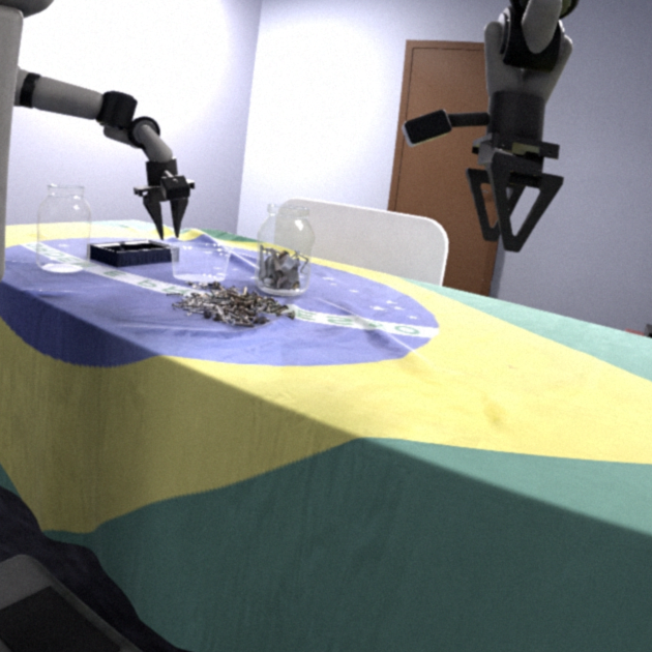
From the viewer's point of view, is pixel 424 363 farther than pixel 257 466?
Yes

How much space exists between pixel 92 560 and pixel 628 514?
122.3cm

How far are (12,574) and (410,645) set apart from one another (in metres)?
0.761

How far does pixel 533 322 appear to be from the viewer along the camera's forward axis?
104.2 cm

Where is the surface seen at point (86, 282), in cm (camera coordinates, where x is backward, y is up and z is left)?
(-88.0, 7.4, 41.4)

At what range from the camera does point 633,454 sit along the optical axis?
49.8 cm

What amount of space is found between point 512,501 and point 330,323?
472 millimetres

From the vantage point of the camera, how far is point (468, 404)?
1.941ft

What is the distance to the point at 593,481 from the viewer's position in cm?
44.1

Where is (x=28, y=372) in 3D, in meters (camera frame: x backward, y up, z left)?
(-0.780, -0.080, 0.473)

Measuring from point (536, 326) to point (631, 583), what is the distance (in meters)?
0.690

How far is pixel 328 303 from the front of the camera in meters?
0.949

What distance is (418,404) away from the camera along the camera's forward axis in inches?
22.66

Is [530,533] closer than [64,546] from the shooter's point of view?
Yes

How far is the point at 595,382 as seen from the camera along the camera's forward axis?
2.351ft

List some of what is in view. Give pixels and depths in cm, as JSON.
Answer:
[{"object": "large clear jar", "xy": [272, 270], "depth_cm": 94.8}, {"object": "clear container", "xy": [186, 261], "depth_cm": 94.7}, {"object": "black tray", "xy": [138, 247], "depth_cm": 116.5}, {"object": "clear glass jar", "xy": [56, 223], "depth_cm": 87.2}]

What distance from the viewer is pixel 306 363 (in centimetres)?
65.2

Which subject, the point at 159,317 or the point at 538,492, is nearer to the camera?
the point at 538,492
